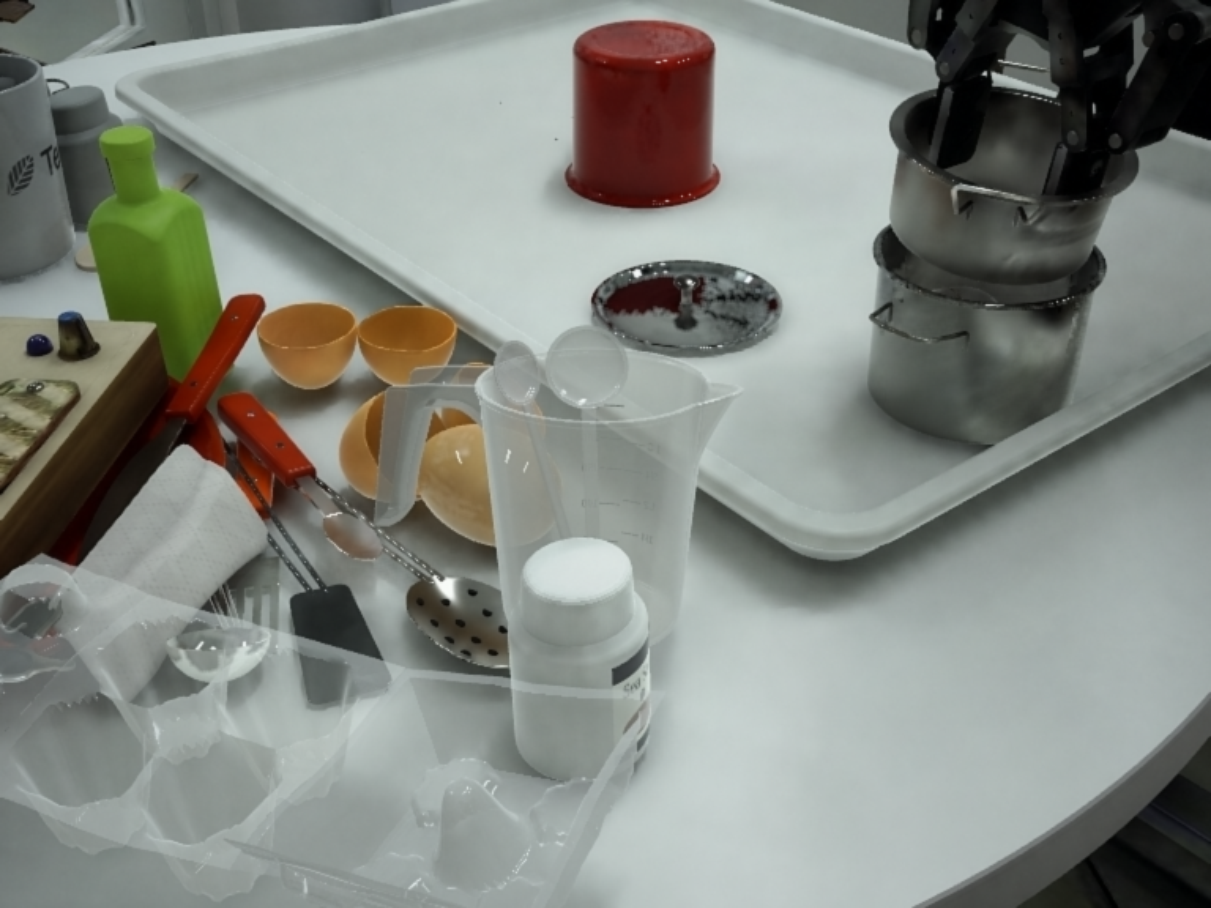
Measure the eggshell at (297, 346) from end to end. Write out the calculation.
Actual span ~ 4.1 cm
Endpoints: (260, 346), (354, 346)
Apparent span = 354 - 260 = 94 px
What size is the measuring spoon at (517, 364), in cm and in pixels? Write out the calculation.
Actual span ~ 2.3 cm
Endpoints: (517, 340), (517, 405)
Apparent span = 405 - 340 = 65 px
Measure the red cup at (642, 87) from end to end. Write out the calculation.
Actual span ~ 11.1 cm
Endpoints: (642, 20), (642, 207)
Apparent span = 207 - 20 = 187 px
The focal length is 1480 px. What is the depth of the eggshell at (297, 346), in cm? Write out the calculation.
Depth = focal length * actual span / apparent span = 1480 * 4.1 / 94 = 64.6 cm
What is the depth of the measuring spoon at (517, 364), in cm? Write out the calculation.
Depth = focal length * actual span / apparent span = 1480 * 2.3 / 65 = 52.4 cm
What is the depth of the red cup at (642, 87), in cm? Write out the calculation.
Depth = focal length * actual span / apparent span = 1480 * 11.1 / 187 = 87.9 cm
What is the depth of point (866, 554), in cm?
57.2
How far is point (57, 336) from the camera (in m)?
0.618
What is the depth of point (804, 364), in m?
0.685
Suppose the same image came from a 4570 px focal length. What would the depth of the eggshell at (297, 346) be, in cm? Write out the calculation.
Depth = focal length * actual span / apparent span = 4570 * 4.1 / 94 = 199.3 cm
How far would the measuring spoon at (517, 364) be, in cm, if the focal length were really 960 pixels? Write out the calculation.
Depth = focal length * actual span / apparent span = 960 * 2.3 / 65 = 34.0 cm
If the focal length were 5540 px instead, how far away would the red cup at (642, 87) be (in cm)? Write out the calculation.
Depth = focal length * actual span / apparent span = 5540 * 11.1 / 187 = 328.8 cm
